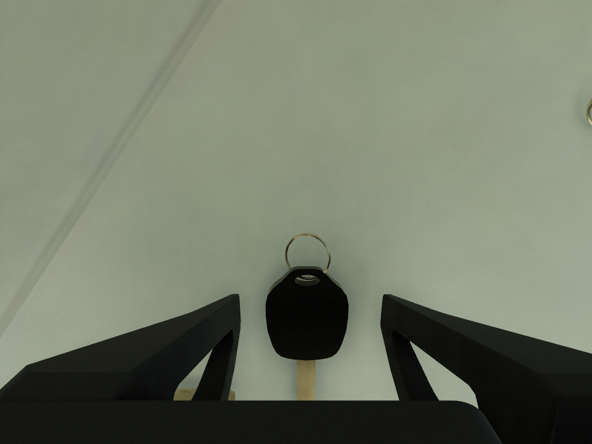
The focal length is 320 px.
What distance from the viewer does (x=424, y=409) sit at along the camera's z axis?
0.043 meters

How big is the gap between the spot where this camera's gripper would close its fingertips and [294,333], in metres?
0.014

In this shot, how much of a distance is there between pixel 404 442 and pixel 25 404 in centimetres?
4.9

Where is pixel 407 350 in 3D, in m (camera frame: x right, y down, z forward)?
(0.037, 0.043, 0.108)

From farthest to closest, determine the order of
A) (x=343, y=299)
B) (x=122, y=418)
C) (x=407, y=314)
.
(x=343, y=299) > (x=407, y=314) > (x=122, y=418)

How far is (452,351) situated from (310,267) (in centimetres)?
6.8

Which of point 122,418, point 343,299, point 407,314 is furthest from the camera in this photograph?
point 343,299

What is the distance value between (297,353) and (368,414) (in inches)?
3.68

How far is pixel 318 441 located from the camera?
4.0cm

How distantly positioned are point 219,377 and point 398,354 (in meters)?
0.058

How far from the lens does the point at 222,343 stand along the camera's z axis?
110 millimetres

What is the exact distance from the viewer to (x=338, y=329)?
13.0 cm

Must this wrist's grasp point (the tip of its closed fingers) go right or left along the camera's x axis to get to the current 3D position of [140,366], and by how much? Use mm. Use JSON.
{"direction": "left", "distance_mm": 30}

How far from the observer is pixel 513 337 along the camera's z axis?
6.6 cm

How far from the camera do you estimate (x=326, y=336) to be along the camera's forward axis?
0.130 metres

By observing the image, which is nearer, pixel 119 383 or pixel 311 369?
pixel 119 383

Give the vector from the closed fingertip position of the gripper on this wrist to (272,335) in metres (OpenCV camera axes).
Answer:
(-0.015, 0.012, 0.005)

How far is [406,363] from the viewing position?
0.104 metres

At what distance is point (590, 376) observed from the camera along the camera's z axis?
1.87 inches

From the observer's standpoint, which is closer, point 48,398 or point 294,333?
point 48,398

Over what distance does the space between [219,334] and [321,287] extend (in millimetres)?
48

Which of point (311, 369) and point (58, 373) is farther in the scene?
point (311, 369)

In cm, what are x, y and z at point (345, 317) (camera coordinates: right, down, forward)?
(2.0, 3.8, 12.9)

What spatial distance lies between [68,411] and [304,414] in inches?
1.22

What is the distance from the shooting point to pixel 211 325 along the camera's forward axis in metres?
0.086

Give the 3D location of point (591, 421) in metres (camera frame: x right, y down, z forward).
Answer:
(0.042, 0.029, 0.046)
